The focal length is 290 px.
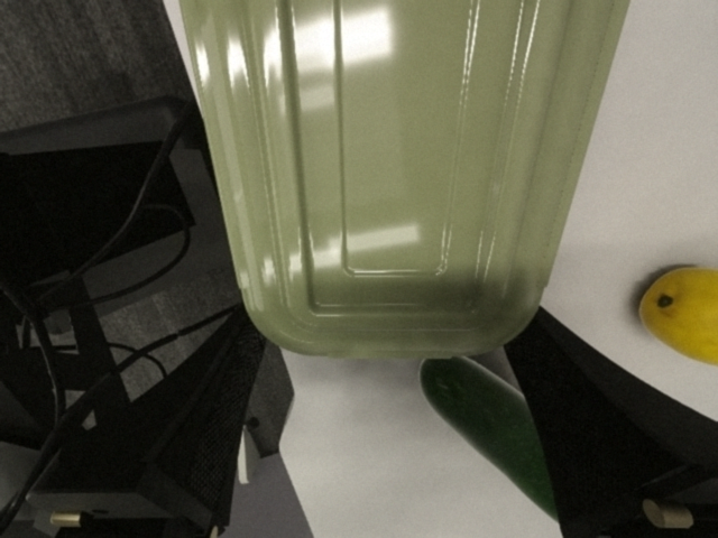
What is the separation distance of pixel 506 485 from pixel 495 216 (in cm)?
24.1

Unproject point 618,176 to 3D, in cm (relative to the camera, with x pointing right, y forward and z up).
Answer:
(12.2, 13.4, 4.3)

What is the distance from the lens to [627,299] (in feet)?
0.52

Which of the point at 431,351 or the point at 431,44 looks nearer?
the point at 431,44

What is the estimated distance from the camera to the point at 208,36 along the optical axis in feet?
0.22

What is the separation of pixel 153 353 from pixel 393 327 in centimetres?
123.7

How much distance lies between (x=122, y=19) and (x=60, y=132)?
1.017 ft

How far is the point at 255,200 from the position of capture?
8.0 centimetres

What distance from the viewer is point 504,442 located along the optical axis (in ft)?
0.47

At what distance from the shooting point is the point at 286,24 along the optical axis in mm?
62

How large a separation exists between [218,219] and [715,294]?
29.31 inches

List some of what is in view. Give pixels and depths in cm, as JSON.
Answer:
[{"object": "black wires", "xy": [61, 425], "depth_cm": 17.0}]

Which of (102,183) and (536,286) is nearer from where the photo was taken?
(536,286)

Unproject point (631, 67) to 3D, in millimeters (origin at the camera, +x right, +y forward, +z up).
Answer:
(112, 118, 83)

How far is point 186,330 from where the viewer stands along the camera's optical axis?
0.690ft

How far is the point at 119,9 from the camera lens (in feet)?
2.18

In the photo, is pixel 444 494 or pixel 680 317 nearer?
pixel 680 317

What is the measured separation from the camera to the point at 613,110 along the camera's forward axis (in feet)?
0.41
